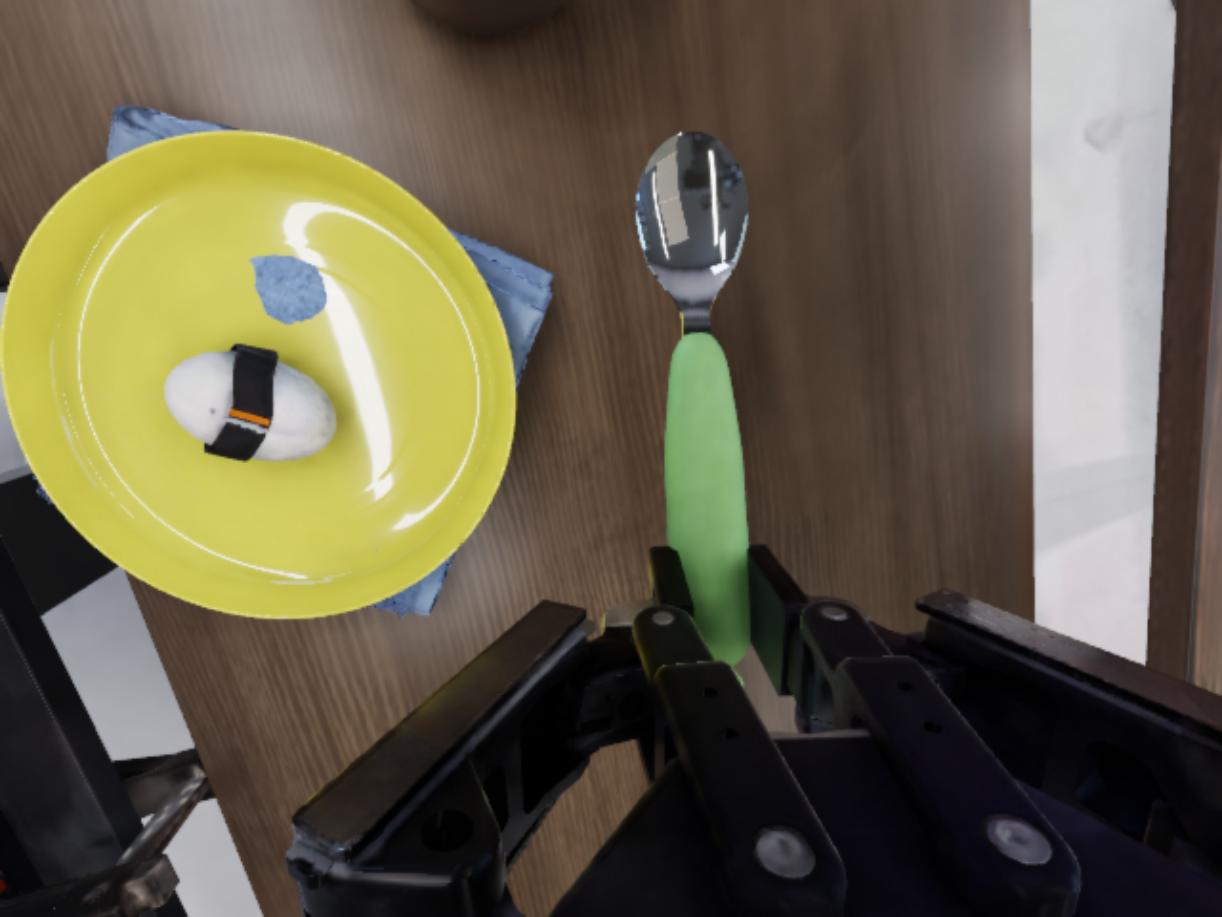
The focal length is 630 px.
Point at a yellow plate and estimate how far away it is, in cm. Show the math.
Pixel: (117, 467)
Edge pixels: (89, 542), (425, 206)
Size in pixels = sqrt((425 - 89)**2 + (542 - 206)**2) = 475 px
Real size ~ 18.5 cm
Depth = focal length * real size / size in pixels = 630 * 18.5 / 475 = 24.5 cm
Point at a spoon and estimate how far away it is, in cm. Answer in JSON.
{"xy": [697, 172], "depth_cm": 17.4}
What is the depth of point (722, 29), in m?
0.265
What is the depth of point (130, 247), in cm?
23.7
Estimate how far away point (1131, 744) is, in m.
0.093
